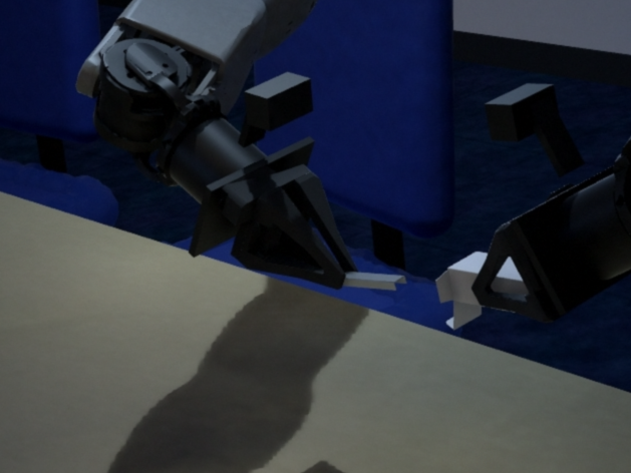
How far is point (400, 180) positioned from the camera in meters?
2.447

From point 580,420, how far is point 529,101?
1.016 feet

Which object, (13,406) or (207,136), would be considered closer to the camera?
(207,136)

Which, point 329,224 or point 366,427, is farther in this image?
point 366,427

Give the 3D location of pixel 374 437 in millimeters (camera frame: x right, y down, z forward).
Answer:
(44, 149, 1464)

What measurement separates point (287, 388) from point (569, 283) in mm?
421

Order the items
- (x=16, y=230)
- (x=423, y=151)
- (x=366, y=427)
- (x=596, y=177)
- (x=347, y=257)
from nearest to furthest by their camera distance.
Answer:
1. (x=596, y=177)
2. (x=347, y=257)
3. (x=366, y=427)
4. (x=16, y=230)
5. (x=423, y=151)

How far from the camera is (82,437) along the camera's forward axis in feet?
5.097

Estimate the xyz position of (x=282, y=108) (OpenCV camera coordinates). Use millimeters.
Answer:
(-22, -86, 1328)

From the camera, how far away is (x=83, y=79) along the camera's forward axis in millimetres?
1439

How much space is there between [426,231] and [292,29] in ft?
2.754

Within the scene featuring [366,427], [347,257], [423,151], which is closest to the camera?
[347,257]

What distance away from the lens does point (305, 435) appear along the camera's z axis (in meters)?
1.488

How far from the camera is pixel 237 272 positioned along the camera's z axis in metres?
1.841

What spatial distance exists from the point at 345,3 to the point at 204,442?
3.600ft

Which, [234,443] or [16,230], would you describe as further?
[16,230]

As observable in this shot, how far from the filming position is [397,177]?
2452 mm

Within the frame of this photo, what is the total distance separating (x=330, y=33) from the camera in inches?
100.17

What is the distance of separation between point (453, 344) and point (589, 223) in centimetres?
42.5

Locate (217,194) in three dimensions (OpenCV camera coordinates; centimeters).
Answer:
(-6.8, -2.9, 135.3)

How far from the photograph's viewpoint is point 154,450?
150.8cm

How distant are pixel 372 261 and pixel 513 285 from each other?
4.356 ft

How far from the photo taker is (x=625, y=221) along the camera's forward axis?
116.3cm
